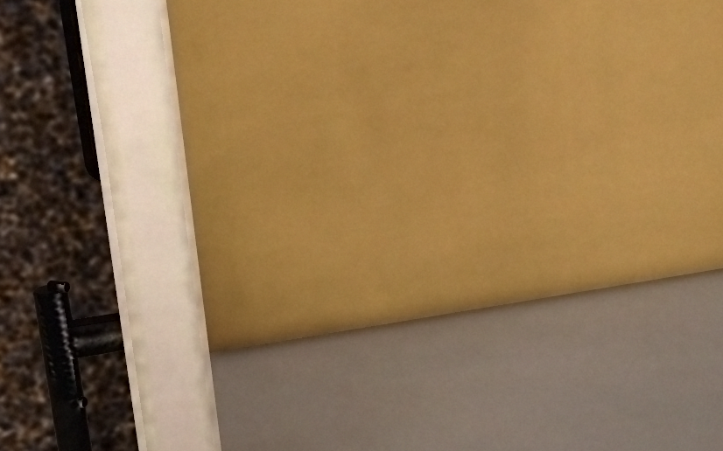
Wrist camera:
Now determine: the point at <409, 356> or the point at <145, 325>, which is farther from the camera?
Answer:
point at <409, 356>
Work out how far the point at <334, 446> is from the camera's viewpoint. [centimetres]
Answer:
23.5
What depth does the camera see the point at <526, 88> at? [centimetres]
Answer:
28.2
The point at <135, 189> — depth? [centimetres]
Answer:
18.0
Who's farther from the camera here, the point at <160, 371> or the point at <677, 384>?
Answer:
point at <677, 384>
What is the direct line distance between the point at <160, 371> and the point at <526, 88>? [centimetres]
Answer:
12.7
